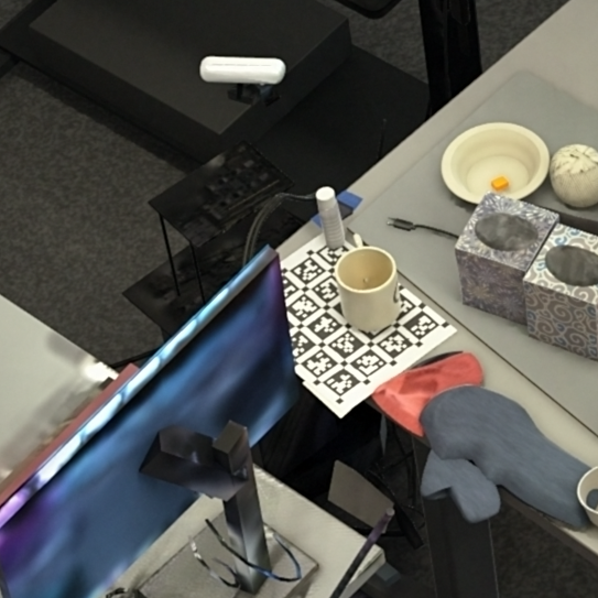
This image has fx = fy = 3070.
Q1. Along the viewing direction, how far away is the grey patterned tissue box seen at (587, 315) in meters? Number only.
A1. 4.19

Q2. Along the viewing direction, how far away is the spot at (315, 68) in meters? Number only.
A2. 5.56

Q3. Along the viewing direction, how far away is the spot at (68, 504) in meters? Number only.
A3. 3.72

